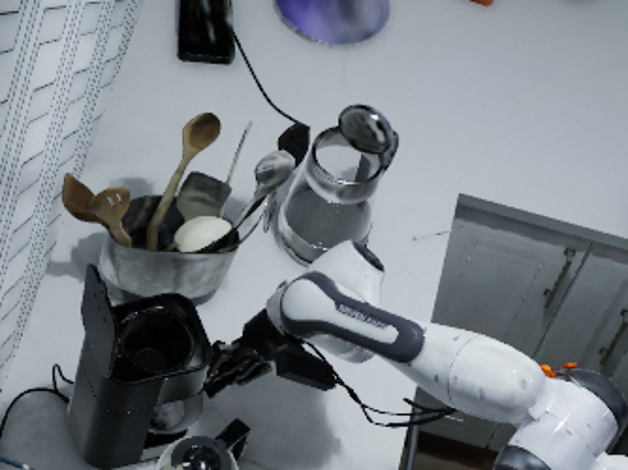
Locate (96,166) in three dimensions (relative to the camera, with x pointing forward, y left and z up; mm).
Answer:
(3583, 371, 117)

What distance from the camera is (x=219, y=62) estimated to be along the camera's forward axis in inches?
148.39

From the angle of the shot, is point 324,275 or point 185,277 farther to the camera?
point 185,277

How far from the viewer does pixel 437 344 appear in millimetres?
2918

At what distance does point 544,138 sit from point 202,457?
3.355 ft

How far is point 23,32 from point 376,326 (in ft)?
2.72

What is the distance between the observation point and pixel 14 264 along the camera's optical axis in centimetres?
292.4

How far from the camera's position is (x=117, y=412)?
309.8 centimetres

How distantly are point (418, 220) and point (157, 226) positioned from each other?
51.5cm

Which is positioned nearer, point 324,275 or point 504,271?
point 324,275

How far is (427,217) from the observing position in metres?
3.66

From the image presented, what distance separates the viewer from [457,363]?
2.89m

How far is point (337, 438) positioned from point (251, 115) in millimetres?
666

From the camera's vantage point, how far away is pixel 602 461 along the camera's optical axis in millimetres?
2862

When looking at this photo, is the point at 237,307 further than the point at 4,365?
Yes

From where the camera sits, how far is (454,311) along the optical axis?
13.187 ft

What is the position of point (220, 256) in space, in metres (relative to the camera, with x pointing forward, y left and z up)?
(3.364, 0.149, -0.035)
